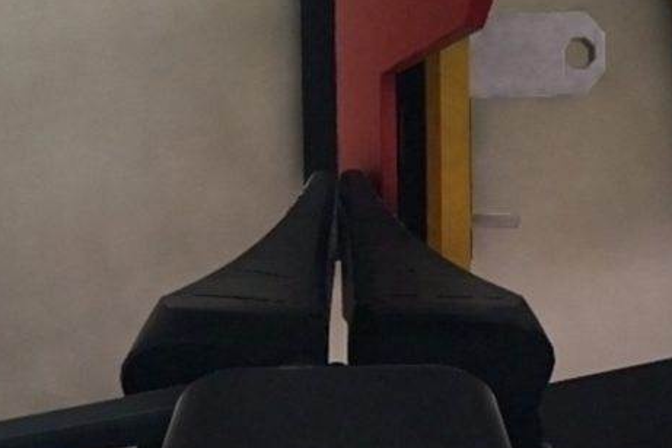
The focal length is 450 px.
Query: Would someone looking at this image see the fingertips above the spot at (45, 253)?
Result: yes
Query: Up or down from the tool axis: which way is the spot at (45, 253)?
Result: down
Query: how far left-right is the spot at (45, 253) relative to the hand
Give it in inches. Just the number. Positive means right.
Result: -6.9
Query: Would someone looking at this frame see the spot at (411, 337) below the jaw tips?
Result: yes
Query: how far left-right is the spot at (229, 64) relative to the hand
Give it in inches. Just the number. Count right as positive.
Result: -2.5
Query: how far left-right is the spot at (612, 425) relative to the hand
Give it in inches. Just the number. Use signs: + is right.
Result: 6.3
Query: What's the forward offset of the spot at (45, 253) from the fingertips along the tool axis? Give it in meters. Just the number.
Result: 0.107
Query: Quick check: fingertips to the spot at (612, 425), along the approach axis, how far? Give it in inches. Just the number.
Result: 2.1
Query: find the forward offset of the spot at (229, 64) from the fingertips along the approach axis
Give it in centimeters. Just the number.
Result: 15.5
